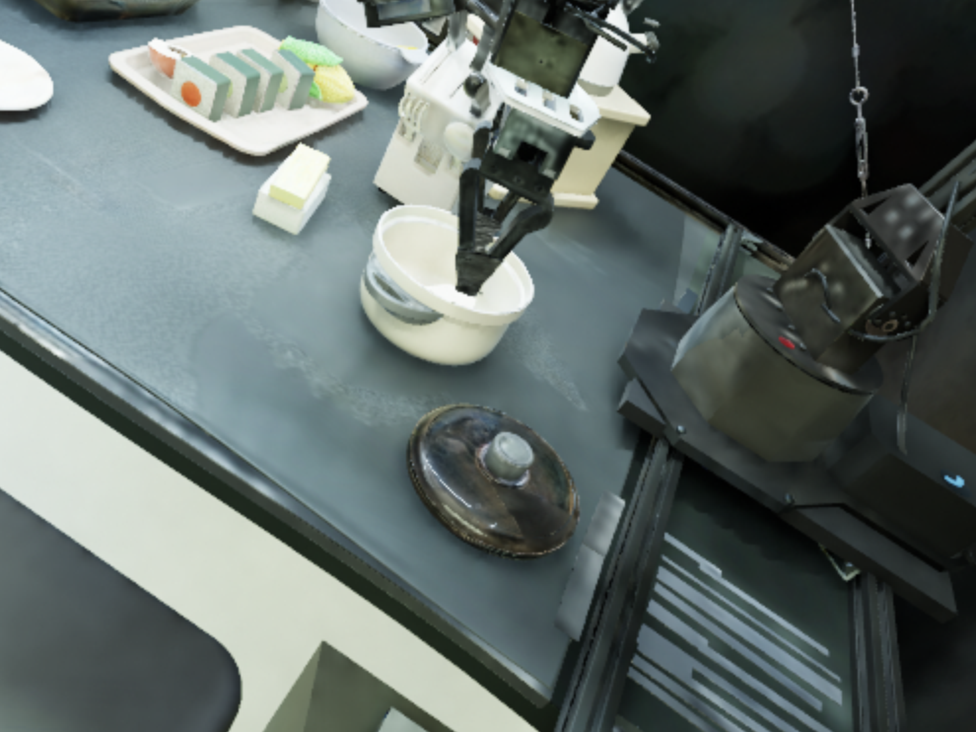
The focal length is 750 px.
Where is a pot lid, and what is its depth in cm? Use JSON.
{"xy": [474, 476], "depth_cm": 43.5}
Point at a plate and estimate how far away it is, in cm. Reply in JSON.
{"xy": [26, 85], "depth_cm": 54.0}
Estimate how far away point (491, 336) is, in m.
0.509
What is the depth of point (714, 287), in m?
0.769
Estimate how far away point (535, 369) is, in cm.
56.7
